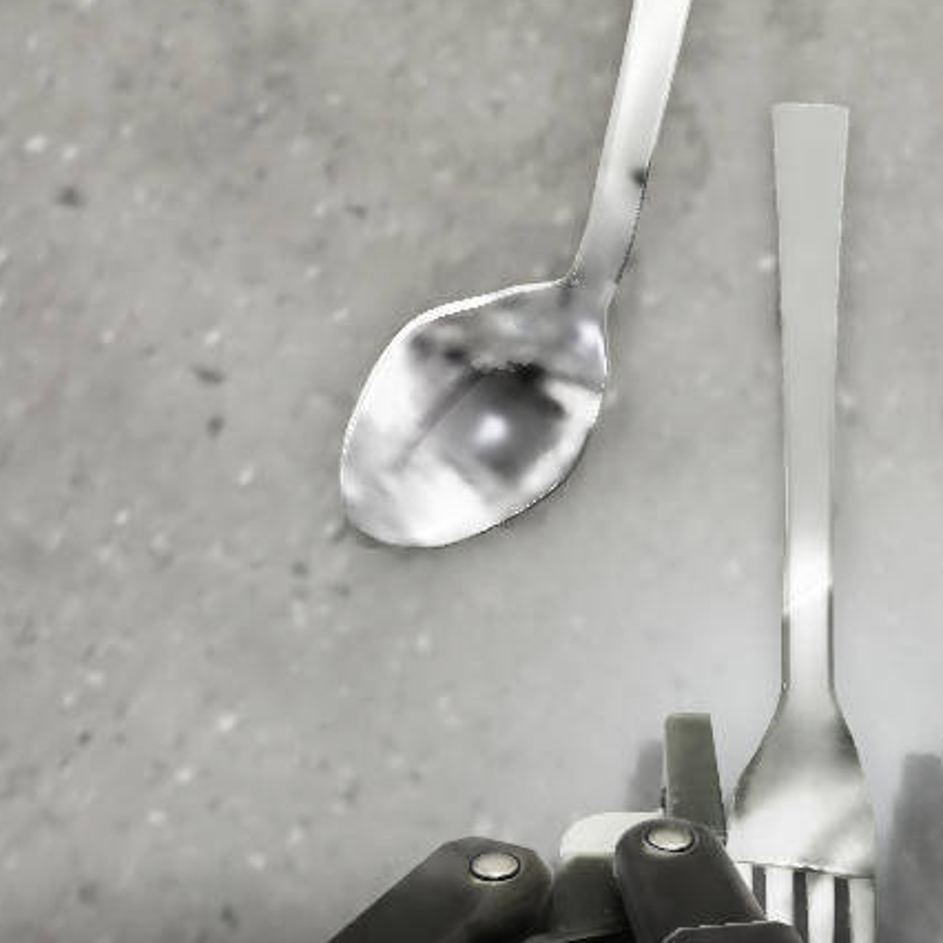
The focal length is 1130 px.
How far ahead of your fingertips is the silver spoon seen at (459, 401), counting only the way the gripper faces? -> about 3.3 centimetres
Tell me which way, left or right, the TCP should go for the silver spoon seen at (459, 401). -> left
Operator question: how far should I jog the arm left/right and up/down to center on the spot at (213, 178)? -> left 10.6 centimetres, up 8.6 centimetres
